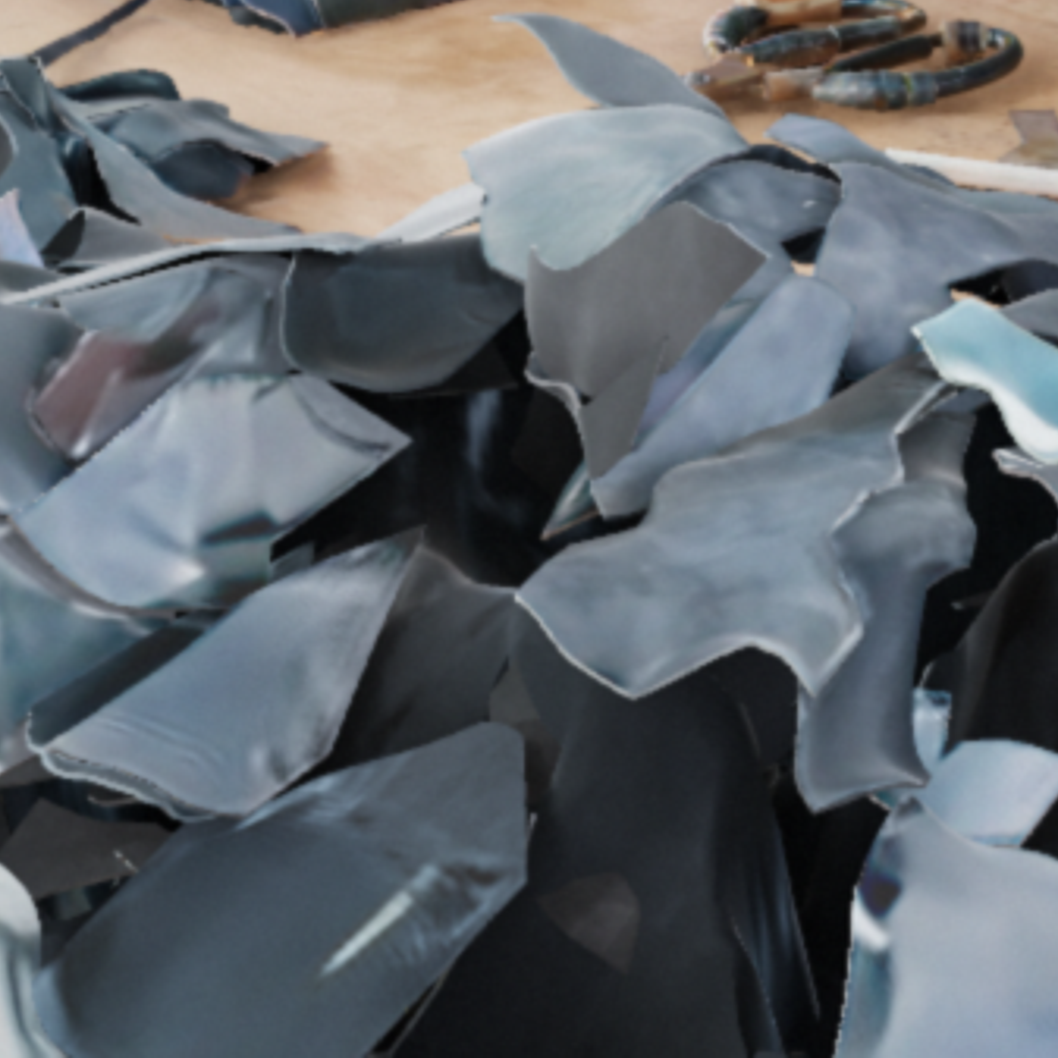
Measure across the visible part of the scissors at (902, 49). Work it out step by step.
Actual size ≈ 12.5 cm
Endpoints: (700, 37), (1022, 57)
Size in the image = sqrt((1022 - 700)^2 + (57 - 37)^2) = 323 px
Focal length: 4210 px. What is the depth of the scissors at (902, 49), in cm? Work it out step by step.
Depth = focal length * actual size / size in the image = 4210 * 12.5 / 323 = 162.9 cm
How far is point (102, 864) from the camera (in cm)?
95.3
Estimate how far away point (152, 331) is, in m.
1.031
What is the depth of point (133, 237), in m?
1.184
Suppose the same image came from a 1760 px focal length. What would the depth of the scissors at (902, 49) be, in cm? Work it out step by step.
Depth = focal length * actual size / size in the image = 1760 * 12.5 / 323 = 68.1 cm
